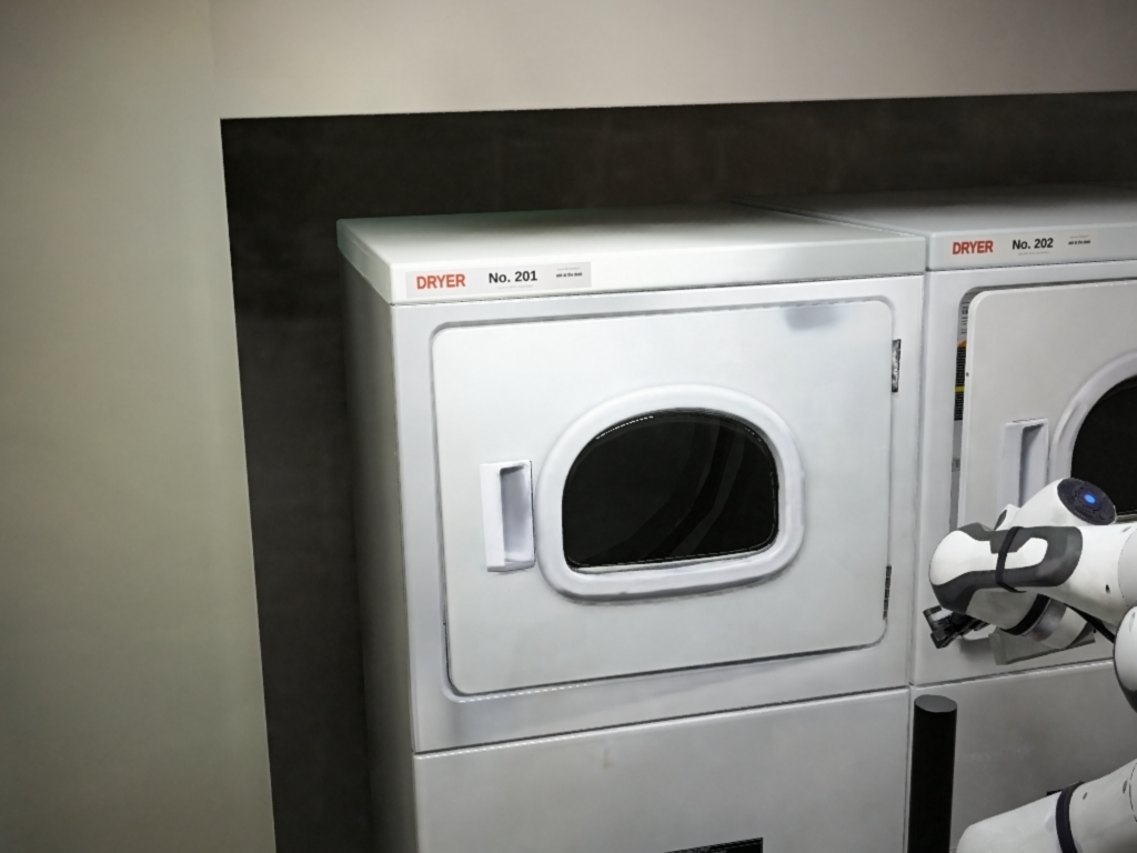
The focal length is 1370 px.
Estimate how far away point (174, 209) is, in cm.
149.1
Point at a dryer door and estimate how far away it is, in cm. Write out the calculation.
Location: (652, 427)
Edges: (439, 512), (889, 482)
Apparent span = √((889 - 439)² + (512 - 482)²) = 451 px
True span ≈ 58.5 cm
Depth = focal length · true span / apparent span = 1370 · 58.5 / 451 = 177.7 cm
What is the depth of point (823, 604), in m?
1.799
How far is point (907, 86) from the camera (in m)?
1.662
